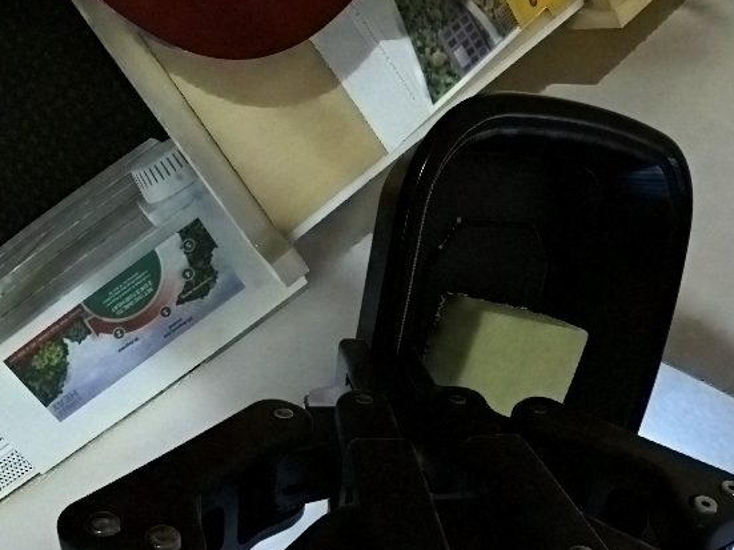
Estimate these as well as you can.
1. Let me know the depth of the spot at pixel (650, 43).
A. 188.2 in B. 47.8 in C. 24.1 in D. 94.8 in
C
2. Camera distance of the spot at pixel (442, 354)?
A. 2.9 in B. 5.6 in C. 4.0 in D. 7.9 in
D
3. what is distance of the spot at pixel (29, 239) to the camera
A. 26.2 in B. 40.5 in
A
